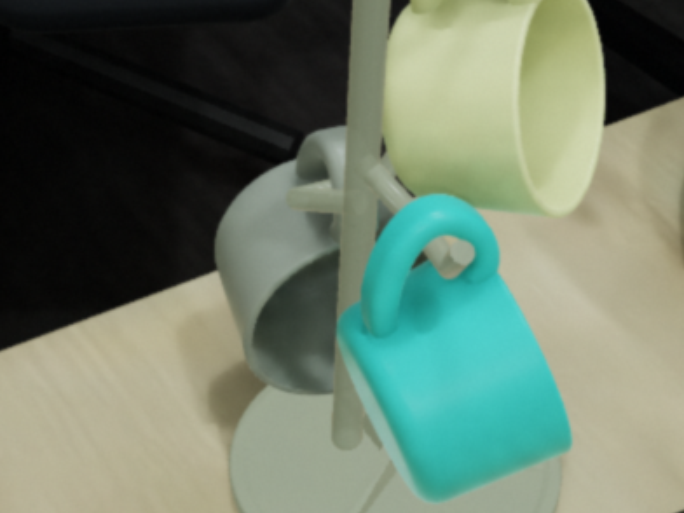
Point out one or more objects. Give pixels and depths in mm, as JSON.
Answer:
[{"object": "pale yellow-green mug", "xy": [503, 121], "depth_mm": 511}, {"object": "teal cup", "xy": [487, 414], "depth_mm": 518}]

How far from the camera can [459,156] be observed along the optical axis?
0.52 meters

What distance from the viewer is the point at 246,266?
0.57 m

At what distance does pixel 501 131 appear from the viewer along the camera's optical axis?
20.17 inches

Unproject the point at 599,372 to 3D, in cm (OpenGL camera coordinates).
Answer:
(7.9, -3.6, -62.9)

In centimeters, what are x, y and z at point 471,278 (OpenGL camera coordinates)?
(3.3, -0.6, -52.3)

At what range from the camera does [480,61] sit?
51.5 cm

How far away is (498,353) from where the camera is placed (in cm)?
51.6

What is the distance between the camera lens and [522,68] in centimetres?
56.9

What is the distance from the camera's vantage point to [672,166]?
706 millimetres

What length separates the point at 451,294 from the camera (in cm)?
52.4
